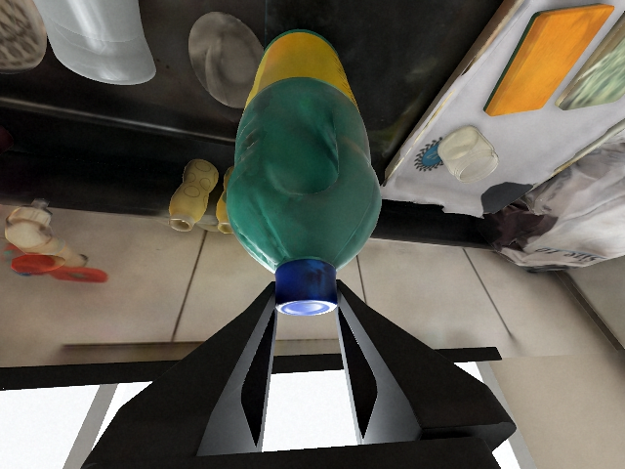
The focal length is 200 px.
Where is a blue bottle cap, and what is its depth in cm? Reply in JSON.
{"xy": [296, 279], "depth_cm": 9.4}
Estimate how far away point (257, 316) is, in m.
0.07
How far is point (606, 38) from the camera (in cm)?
24.0
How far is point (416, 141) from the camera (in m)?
0.31
